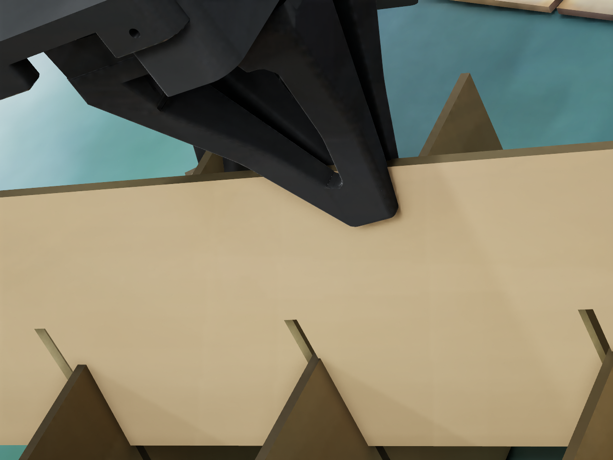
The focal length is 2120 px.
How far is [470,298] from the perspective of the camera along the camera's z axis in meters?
0.526

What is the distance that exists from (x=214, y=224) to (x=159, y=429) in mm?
97

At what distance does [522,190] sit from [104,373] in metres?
0.165

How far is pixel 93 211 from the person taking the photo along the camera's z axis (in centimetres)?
55.8

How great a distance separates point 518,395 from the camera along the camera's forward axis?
545 mm

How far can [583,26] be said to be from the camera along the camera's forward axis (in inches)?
32.26

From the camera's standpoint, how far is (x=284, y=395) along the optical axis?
0.583m

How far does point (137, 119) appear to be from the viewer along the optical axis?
19.60 inches

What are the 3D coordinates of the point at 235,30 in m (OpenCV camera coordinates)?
(-0.015, -0.041, 0.439)

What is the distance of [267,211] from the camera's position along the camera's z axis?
0.532 metres

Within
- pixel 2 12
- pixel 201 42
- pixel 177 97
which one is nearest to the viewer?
pixel 201 42

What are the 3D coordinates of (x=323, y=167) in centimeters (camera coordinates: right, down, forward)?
(0.4, -1.5, 51.1)

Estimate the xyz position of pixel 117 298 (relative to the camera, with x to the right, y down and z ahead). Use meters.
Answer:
(-0.052, 0.019, 0.580)

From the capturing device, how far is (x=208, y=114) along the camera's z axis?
50.0 cm

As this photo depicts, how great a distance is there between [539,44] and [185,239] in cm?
30.6

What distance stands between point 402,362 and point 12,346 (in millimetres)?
126

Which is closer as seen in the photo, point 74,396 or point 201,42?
point 201,42

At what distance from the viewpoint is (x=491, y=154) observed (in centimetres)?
49.1

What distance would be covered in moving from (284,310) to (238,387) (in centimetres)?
4.1

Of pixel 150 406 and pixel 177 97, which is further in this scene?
pixel 150 406

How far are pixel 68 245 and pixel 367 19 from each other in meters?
0.126

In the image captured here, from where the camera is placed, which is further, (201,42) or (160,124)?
(160,124)

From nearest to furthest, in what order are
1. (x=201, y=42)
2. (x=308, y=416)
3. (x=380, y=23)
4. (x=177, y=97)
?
(x=201, y=42), (x=177, y=97), (x=308, y=416), (x=380, y=23)
